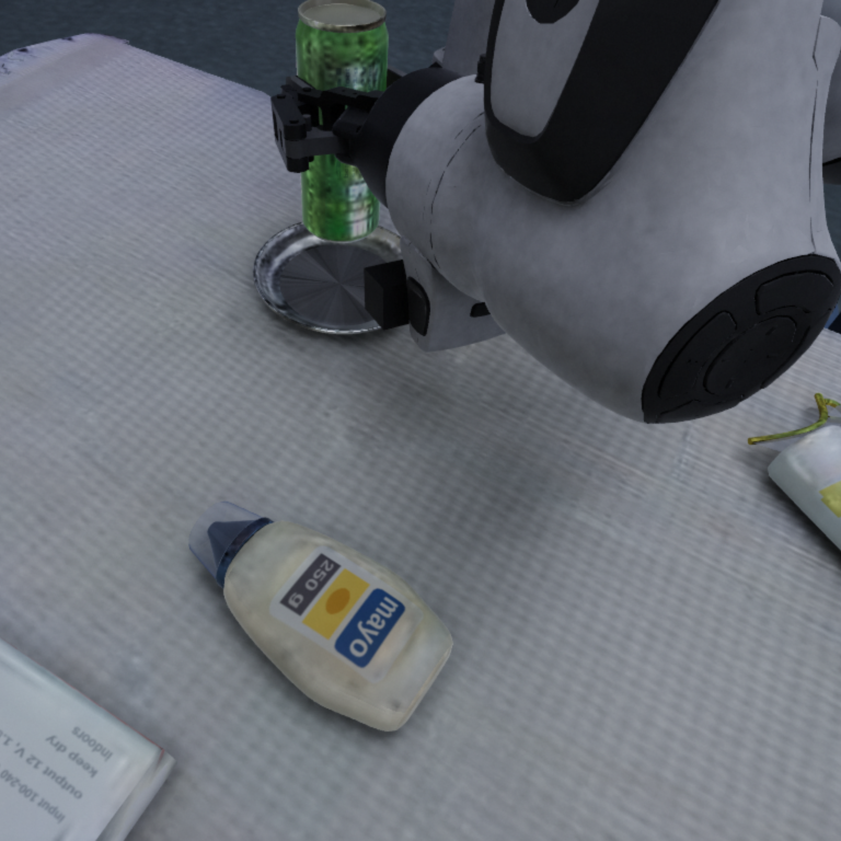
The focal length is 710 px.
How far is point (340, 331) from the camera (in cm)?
51.9
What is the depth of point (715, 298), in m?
0.198
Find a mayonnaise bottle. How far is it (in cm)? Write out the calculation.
Position in the image: (340, 632)
Edge pixels: (234, 556), (430, 687)
Size in the image = √((430 − 234)² + (687 − 556)²) = 236 px
True size ≈ 11.9 cm
Distance = focal length × true size ÷ size in the image = 710 × 11.9 ÷ 236 = 35.8 cm
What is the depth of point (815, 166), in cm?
20.0
